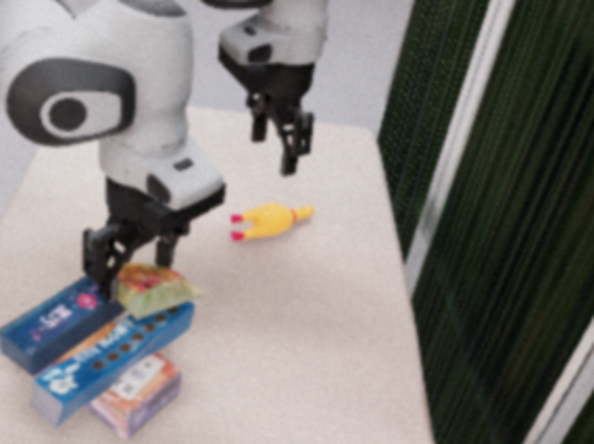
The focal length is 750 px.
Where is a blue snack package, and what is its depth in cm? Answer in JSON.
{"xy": [86, 384], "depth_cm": 78.5}
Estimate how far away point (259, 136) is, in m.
1.08
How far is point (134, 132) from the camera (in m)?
0.69
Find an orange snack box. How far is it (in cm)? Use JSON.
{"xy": [146, 399], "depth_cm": 83.1}
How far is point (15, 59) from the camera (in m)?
0.63
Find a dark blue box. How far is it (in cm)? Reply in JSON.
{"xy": [32, 353], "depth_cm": 81.2}
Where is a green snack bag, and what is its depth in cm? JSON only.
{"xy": [165, 292], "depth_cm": 84.8}
